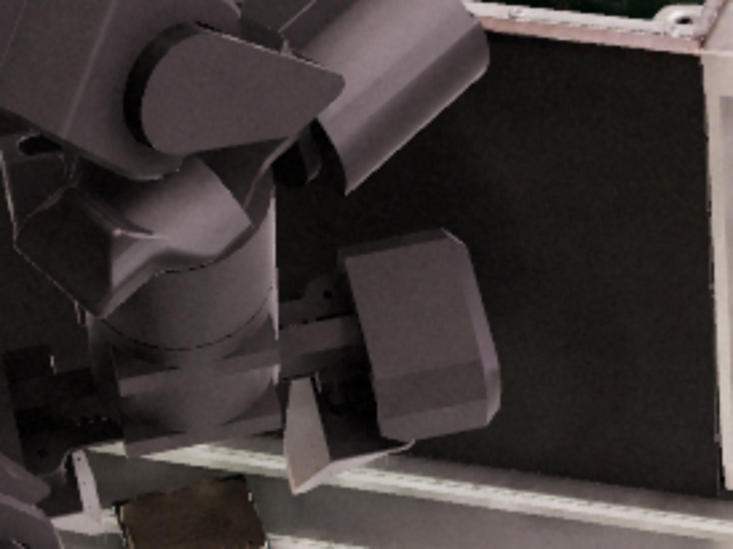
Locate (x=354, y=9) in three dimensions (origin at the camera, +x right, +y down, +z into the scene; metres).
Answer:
(-0.003, -0.076, 1.215)

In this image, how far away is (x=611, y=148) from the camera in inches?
51.56

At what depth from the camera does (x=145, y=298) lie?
1202mm

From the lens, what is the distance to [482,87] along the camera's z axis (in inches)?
51.65

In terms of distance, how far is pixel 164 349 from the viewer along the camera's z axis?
1226mm

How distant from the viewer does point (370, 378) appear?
1308 millimetres

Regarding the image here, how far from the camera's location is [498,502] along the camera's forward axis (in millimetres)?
1403

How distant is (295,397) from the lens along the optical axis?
1344mm

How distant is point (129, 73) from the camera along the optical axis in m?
1.136

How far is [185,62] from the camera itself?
113.8cm

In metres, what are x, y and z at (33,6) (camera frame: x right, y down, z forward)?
(-0.088, -0.070, 1.116)
